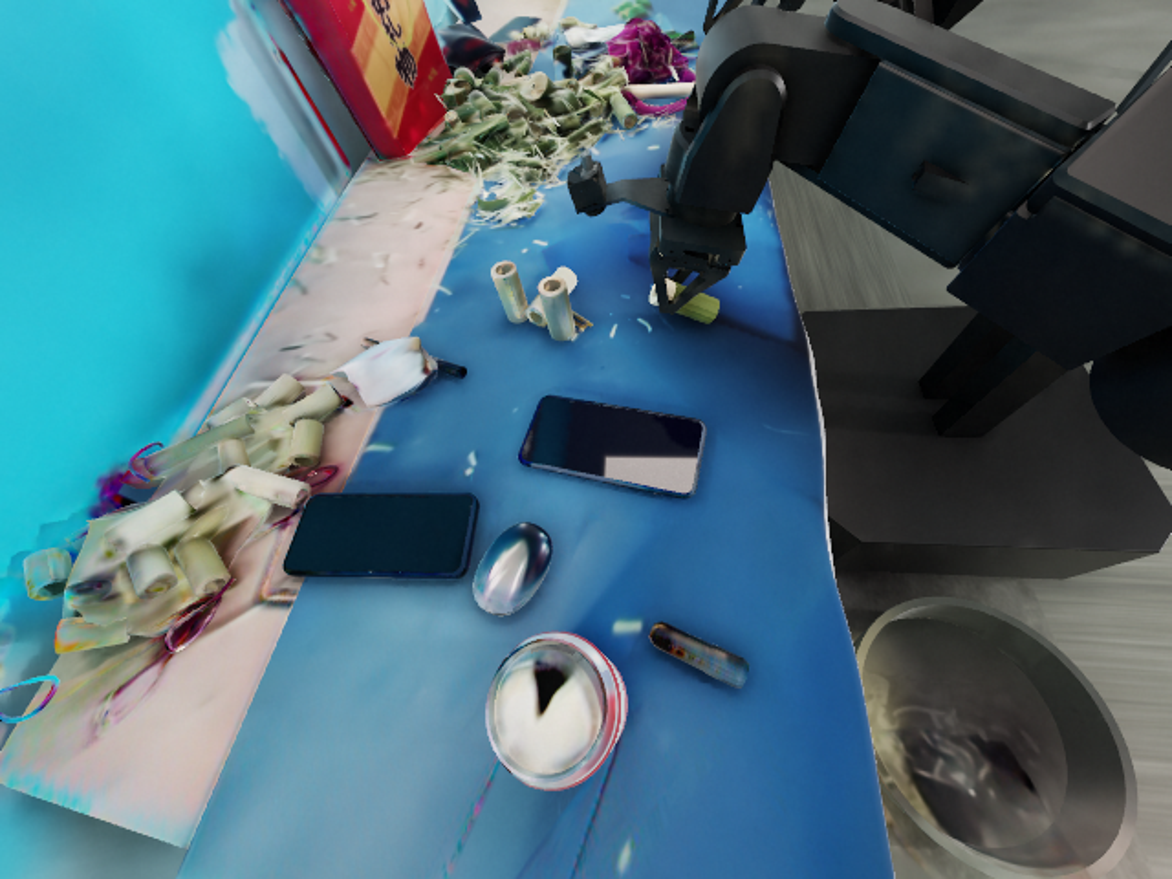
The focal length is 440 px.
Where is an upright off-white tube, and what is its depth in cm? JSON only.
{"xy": [508, 282], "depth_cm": 43.2}
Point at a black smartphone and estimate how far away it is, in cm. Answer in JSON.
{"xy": [416, 522], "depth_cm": 35.9}
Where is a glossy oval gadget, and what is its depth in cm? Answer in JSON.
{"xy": [524, 542], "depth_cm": 32.6}
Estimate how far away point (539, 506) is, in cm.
36.8
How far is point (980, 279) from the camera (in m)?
0.24
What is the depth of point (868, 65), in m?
0.24
